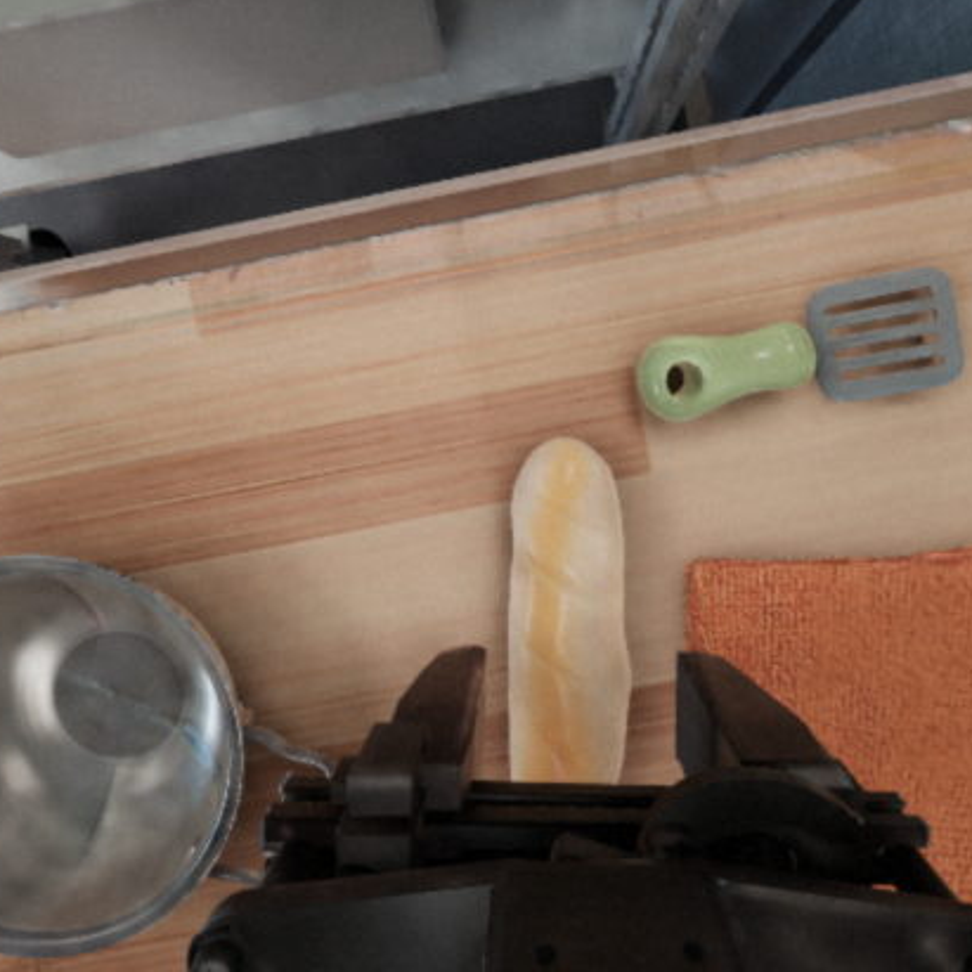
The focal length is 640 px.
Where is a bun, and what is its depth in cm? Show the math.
Position in the image: (582, 530)
Edges: (509, 611), (621, 611)
Size in pixels = 621 − 509 = 112 px
Physical size ≈ 2.9 cm
Depth = focal length × physical size ÷ size in pixels = 640 × 2.9 ÷ 112 = 16.6 cm
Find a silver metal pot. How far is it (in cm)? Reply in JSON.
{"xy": [72, 743], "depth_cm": 18.0}
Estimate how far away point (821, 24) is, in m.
0.403
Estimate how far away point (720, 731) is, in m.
0.105
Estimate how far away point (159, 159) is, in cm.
50.1
